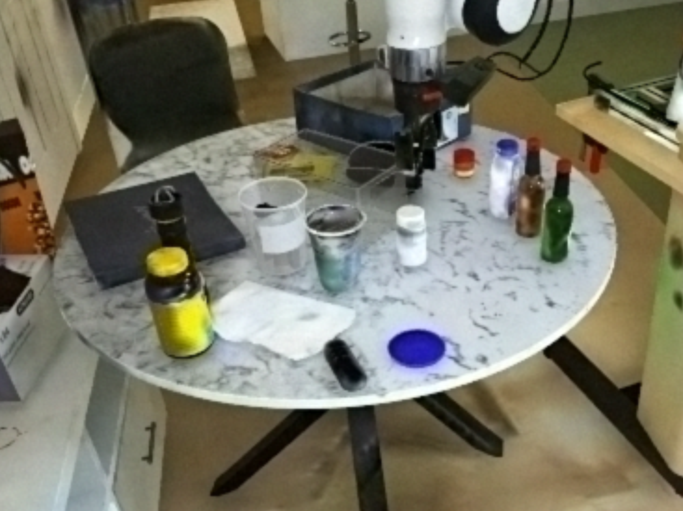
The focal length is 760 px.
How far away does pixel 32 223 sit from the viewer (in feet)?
5.368

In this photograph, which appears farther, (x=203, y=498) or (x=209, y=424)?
(x=209, y=424)

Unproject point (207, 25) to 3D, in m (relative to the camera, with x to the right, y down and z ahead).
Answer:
(-0.424, -0.733, 2.575)

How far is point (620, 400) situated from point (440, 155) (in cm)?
79.6

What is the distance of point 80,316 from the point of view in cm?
127.6

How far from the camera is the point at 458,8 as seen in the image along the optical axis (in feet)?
3.592

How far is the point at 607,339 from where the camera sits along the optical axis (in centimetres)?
223.5

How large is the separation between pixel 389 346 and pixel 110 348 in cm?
43.0

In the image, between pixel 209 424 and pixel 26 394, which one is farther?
pixel 209 424

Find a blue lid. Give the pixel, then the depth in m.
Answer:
(423,353), 1.123 m

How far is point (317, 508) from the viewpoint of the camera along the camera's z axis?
1.797 m

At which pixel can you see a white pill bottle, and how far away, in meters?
(417, 249), 1.313 meters

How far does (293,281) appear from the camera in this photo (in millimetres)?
1320

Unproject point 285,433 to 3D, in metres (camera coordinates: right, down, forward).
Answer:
(-0.125, 0.401, 1.699)

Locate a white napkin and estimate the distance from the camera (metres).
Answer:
(241, 316), 1.239 metres

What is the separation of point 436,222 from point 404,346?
15.14 inches

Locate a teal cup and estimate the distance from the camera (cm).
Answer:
(337,255), 122.6 cm

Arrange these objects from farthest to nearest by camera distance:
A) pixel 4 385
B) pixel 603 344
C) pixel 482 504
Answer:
pixel 603 344
pixel 482 504
pixel 4 385

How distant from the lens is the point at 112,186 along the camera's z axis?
5.513ft

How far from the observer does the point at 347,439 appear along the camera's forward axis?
77.98 inches

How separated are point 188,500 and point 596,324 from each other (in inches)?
51.21
